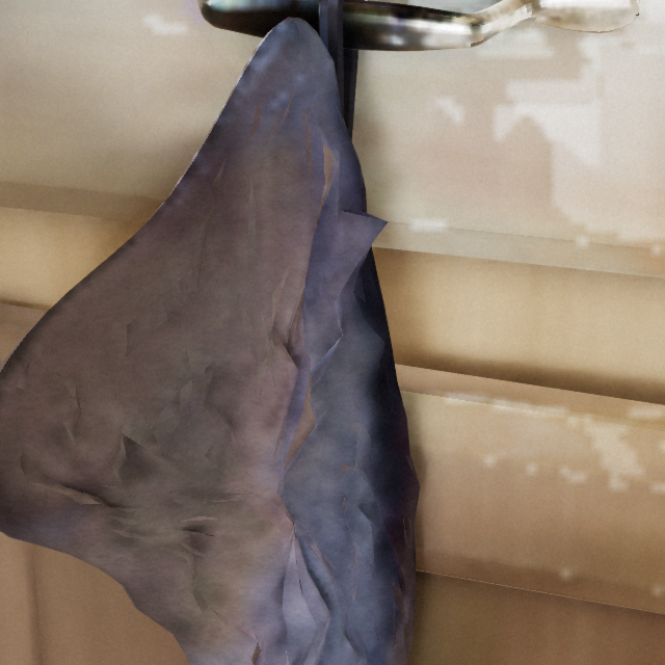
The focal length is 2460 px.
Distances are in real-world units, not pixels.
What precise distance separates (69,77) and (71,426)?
9.6cm

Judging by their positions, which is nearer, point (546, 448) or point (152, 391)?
point (152, 391)

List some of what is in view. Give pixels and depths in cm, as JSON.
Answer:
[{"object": "dark hanging cloth", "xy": [153, 377], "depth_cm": 55.8}]

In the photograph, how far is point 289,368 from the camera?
22.28 inches

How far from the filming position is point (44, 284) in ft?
2.162

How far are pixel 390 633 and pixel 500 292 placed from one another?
0.297ft

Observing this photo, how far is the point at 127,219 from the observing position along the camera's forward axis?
0.629m

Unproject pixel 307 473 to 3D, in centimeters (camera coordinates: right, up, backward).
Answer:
(-0.6, -3.4, -58.7)

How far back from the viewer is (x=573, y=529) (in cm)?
61.3

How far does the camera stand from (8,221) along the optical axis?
65.2 centimetres

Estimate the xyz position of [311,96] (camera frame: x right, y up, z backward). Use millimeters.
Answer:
(-5, 52, -542)

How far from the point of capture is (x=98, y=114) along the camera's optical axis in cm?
60.8

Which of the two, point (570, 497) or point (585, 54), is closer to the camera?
point (585, 54)

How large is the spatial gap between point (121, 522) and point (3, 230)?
0.113 m

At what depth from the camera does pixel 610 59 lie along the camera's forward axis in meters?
0.566

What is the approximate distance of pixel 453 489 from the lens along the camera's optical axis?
2.032 feet

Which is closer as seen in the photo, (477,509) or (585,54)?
(585,54)

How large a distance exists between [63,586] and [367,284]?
165mm
